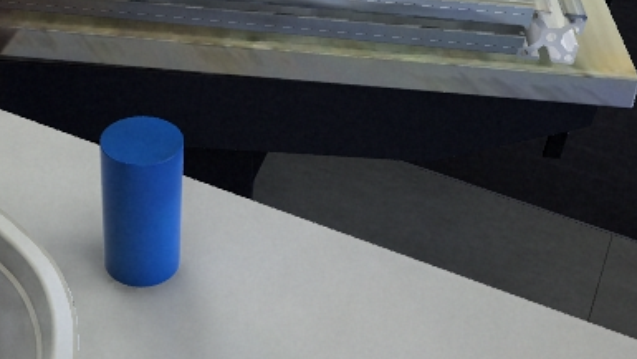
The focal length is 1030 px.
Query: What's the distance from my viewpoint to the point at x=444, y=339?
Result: 38.7 cm
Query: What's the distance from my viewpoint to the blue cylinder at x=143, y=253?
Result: 37.8 cm
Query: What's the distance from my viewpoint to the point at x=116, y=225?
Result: 37.1 cm
